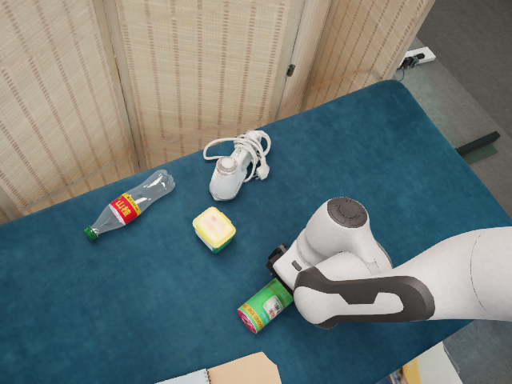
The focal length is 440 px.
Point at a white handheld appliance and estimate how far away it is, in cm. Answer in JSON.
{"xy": [230, 187], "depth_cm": 107.0}
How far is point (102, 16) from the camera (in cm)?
108.4
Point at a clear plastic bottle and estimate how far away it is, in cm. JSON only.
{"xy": [138, 202], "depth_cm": 102.4}
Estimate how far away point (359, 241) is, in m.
0.711
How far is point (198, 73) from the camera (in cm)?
124.8
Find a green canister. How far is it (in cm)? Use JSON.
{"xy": [260, 303], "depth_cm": 93.8}
